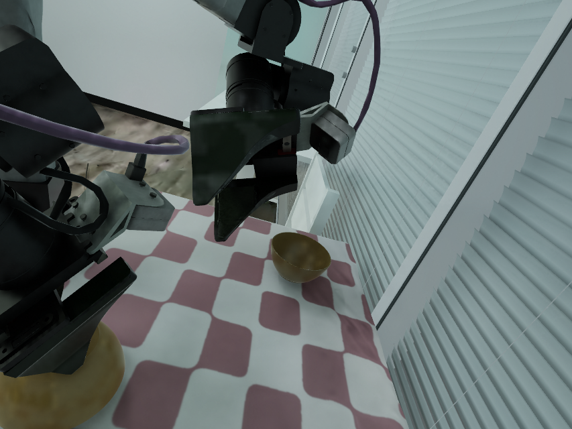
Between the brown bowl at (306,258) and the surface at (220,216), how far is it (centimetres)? ~32.9 centimetres
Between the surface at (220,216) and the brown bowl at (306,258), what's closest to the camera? the surface at (220,216)
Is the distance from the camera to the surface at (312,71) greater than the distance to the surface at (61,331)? yes
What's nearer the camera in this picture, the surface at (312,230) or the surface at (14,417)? the surface at (14,417)
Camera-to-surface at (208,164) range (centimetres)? ~28.1 centimetres
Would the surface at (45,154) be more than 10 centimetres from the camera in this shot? yes
